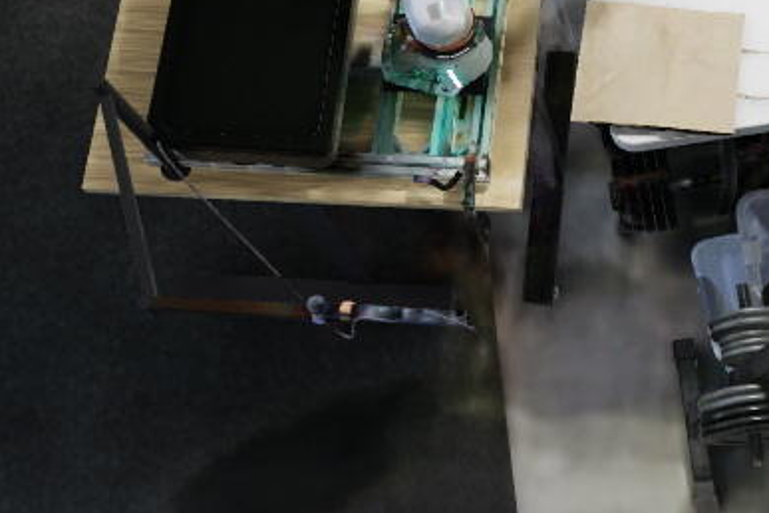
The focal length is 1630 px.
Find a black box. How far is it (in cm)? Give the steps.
Pixel: (245, 102)
Endpoints: (164, 32), (349, 58)
Size in the image = √((349 − 164)² + (58 − 32)²) = 187 px
Real size ≈ 37.9 cm
Distance = focal length × real size ÷ size in the image = 1630 × 37.9 ÷ 187 = 330.4 cm
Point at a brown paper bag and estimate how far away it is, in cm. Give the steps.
Pixel: (638, 58)
Endpoints: (578, 60), (738, 76)
Size in the image = √((738 − 578)² + (76 − 60)²) = 161 px
Real size ≈ 30.1 cm
Distance = focal length × real size ÷ size in the image = 1630 × 30.1 ÷ 161 = 304.7 cm
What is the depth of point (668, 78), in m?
3.050
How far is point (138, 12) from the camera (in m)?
3.491
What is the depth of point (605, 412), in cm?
370.0
